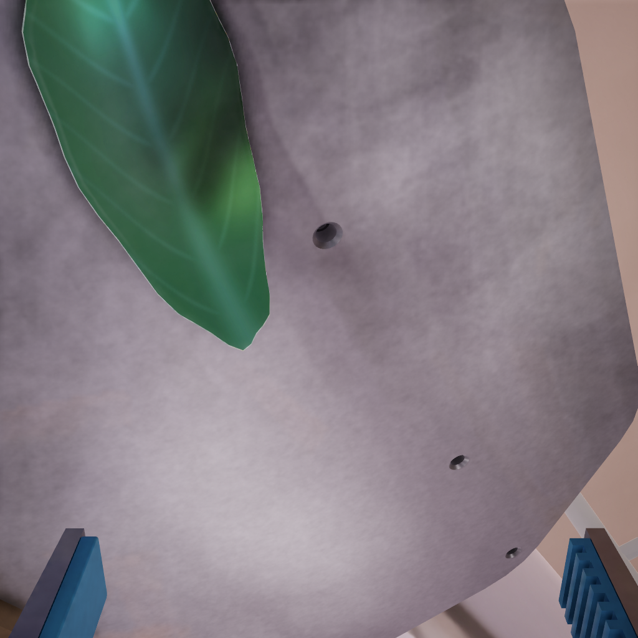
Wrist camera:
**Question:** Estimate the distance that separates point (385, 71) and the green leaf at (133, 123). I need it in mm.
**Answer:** approx. 89 millimeters

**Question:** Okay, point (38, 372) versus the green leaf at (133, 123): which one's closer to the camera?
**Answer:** the green leaf at (133, 123)

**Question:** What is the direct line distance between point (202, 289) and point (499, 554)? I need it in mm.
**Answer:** approx. 369 millimeters

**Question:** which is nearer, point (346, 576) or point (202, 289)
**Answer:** point (202, 289)

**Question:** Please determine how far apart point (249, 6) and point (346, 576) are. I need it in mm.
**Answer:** approx. 360 millimeters

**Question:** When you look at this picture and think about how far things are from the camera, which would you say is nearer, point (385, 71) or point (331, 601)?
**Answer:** point (385, 71)

